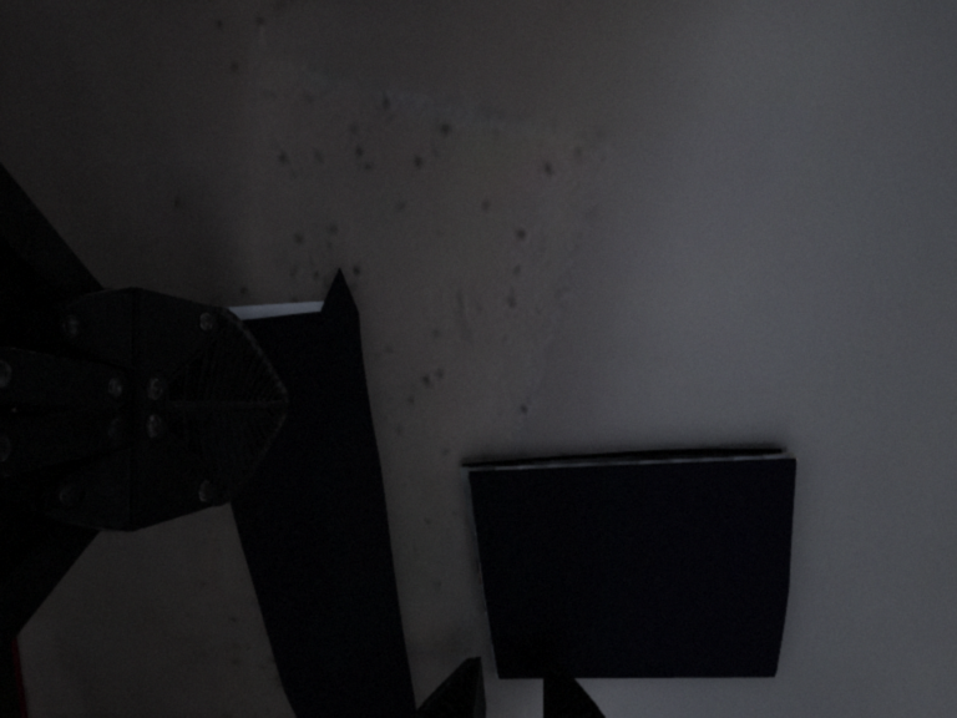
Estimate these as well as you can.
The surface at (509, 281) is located 87 millimetres from the end effector's fingertips.
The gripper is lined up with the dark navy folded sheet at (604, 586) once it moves 108 millimetres right and 64 millimetres down.
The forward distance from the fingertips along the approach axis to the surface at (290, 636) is 68 millimetres.
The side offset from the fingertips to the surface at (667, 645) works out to 132 millimetres right.
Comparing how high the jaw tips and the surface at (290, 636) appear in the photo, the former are higher.
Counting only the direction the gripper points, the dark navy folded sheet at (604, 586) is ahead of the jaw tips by 48 millimetres.
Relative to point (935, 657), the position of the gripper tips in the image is higher.
